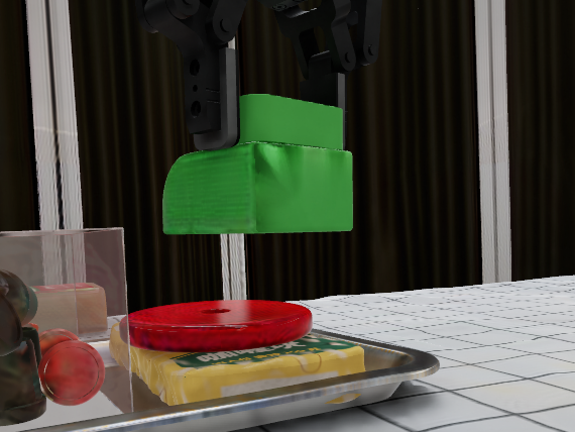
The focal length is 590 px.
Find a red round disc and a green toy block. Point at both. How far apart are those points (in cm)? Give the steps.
Red round disc: pixel (212, 335), depth ≈ 25.5 cm
Green toy block: pixel (268, 172), depth ≈ 23.5 cm
Gap across the image ≈ 7.1 cm
Depth gap = 25.5 - 23.5 = 2.0 cm
Total distance = sqrt(gap across the image^2 + depth gap^2) = sqrt(7.1^2 + 2.0^2) = 7.4 cm
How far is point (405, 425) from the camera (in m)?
0.227
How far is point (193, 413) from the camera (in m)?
0.201
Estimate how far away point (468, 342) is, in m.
0.387
